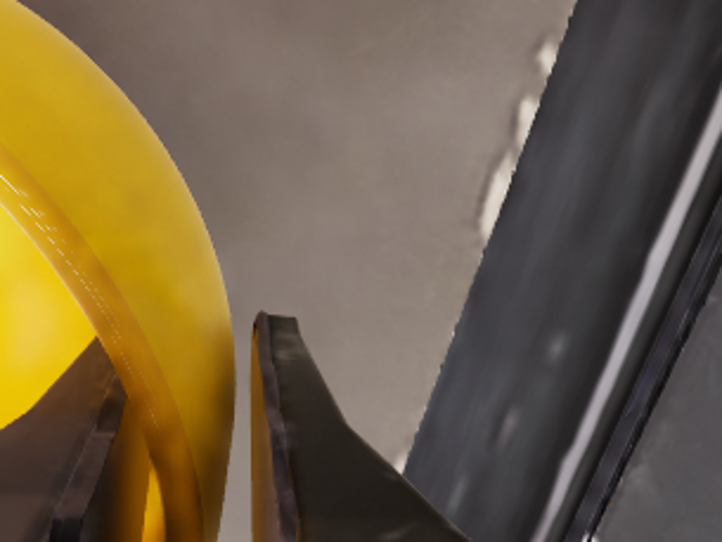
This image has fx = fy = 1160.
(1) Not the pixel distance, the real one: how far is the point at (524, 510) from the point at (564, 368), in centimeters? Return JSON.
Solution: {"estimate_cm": 3.3}
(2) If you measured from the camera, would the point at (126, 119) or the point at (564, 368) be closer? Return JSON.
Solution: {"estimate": "point at (126, 119)"}
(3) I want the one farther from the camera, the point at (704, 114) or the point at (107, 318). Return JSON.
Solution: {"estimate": "point at (704, 114)"}
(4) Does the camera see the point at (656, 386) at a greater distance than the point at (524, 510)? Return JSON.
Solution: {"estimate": false}
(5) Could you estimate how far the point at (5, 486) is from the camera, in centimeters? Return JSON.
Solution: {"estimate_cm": 9.0}
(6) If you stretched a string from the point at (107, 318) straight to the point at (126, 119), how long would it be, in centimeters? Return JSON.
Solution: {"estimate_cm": 2.9}
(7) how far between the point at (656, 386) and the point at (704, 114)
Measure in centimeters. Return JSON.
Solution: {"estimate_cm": 4.4}
